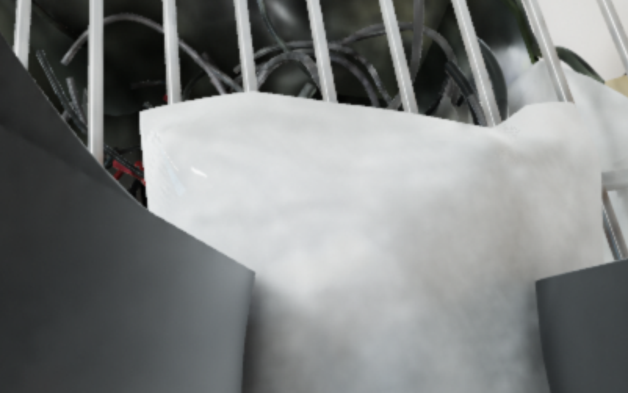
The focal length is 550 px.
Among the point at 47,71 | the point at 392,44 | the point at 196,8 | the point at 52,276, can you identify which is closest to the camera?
the point at 52,276

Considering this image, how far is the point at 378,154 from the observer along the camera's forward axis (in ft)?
0.332

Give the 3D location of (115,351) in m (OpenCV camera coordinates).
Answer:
(-0.012, 0.010, 0.035)

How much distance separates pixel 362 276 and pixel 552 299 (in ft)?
0.103

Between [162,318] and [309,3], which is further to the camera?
[309,3]

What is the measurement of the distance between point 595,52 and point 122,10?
0.677m

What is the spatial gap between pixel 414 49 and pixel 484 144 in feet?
0.531

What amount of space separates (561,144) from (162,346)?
9.0 cm

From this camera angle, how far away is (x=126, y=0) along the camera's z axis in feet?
1.003

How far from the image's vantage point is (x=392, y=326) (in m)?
0.081

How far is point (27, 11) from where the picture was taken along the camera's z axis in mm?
156

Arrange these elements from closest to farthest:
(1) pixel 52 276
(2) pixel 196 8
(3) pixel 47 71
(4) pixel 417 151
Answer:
1. (1) pixel 52 276
2. (4) pixel 417 151
3. (3) pixel 47 71
4. (2) pixel 196 8

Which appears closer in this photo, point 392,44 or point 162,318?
point 162,318

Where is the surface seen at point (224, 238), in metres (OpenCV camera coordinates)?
(-0.014, 0.007, 0.087)

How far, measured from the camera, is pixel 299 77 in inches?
13.85

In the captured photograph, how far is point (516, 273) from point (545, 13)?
916 mm

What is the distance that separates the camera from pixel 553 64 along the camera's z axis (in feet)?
0.466

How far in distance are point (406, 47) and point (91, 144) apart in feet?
0.765

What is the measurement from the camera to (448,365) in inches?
3.24

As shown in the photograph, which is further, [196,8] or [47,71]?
[196,8]

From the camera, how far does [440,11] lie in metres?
0.304

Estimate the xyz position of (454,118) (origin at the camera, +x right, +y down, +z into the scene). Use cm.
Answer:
(7.0, -3.9, 27.2)

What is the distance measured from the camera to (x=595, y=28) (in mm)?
748
